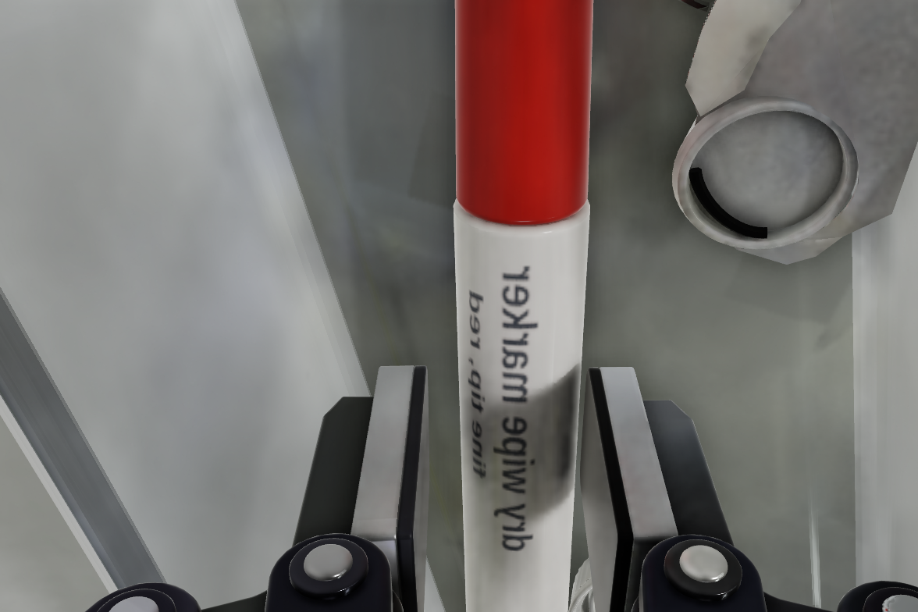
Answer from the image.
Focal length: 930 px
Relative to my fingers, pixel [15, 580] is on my left.
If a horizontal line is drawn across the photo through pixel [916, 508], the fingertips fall above it.
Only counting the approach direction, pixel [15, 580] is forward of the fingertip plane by 3.6 centimeters.
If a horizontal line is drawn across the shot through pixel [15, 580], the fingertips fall above it.
